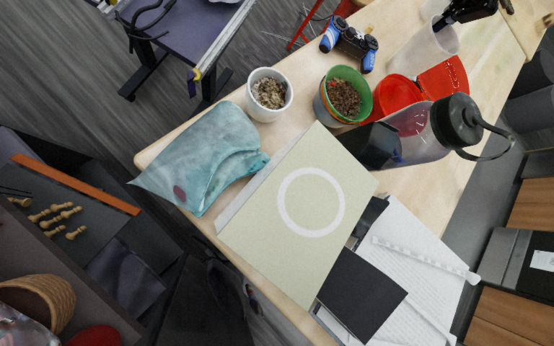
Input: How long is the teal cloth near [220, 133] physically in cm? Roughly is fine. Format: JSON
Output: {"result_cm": 18}
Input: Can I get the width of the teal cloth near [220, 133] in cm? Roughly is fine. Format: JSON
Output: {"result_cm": 12}
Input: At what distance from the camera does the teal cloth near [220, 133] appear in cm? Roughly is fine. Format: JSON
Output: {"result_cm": 30}
